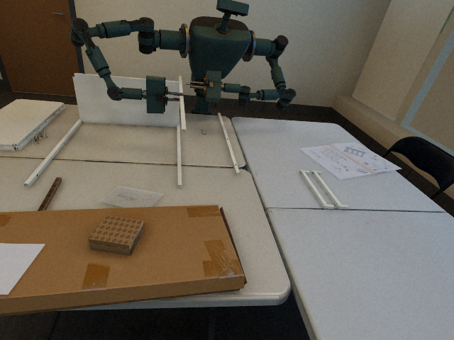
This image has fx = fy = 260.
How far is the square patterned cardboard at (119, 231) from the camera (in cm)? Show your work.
True span ≈ 10.8 cm
Opposite edges: (95, 228), (137, 234)
Span in the image = √((137 − 95)² + (234 − 228)²) = 42 px
Depth = focal length × true span / span in the image = 260 × 10.8 / 42 = 66.9 cm
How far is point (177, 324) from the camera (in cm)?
128.5
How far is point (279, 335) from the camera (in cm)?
129.8
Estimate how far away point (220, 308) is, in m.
1.377
